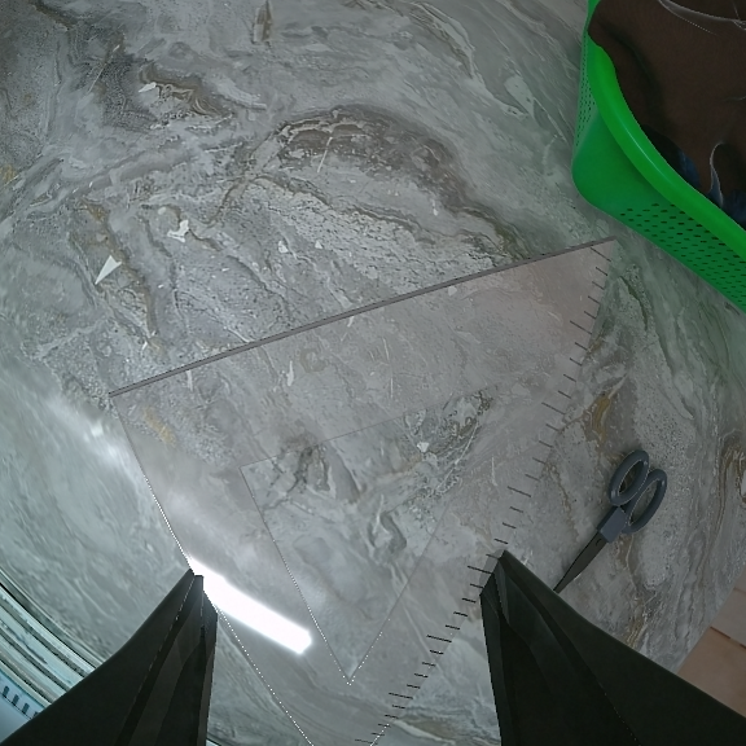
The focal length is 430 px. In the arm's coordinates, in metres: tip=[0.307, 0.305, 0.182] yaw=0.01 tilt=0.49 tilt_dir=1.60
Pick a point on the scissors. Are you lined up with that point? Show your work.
Scissors: pixel (628, 497)
Going straight down, the gripper lands at: (333, 473)
Error right in the image ≈ 0.187 m
Error up in the image ≈ -0.031 m
Image right, in the arm's axes = (cos(yaw), sin(yaw)) = (cos(0.01), sin(0.01)) = (1.000, 0.010)
Image up, in the arm's axes = (-sin(yaw), cos(yaw)) = (-0.010, 1.000)
Move = error right × image right + error up × image up = 0.187 × (1.000, 0.010) + (-0.031) × (-0.010, 1.000) = (0.187, -0.029) m
Goal = tip + move = (0.307, 0.305) + (0.187, -0.029) = (0.494, 0.276) m
Distance to move = √(0.187² + (-0.029)²) = 0.189 m
Lined up (within 0.02 m)? 0.189 ≥ 0.02, so no
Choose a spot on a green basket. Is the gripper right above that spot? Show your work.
Green basket: pixel (622, 184)
Going straight down, the gripper lands at: (333, 473)
Error right in the image ≈ 0.158 m
Error up in the image ≈ 0.148 m
Image right, in the arm's axes = (cos(yaw), sin(yaw)) = (cos(0.01), sin(0.01)) = (1.000, 0.010)
Image up, in the arm's axes = (-sin(yaw), cos(yaw)) = (-0.010, 1.000)
Move = error right × image right + error up × image up = 0.158 × (1.000, 0.010) + 0.148 × (-0.010, 1.000) = (0.157, 0.150) m
Goal = tip + move = (0.307, 0.305) + (0.157, 0.150) = (0.464, 0.455) m
Distance to move = √(0.157² + 0.150²) = 0.217 m
Lined up (within 0.02 m)? 0.217 ≥ 0.02, so no
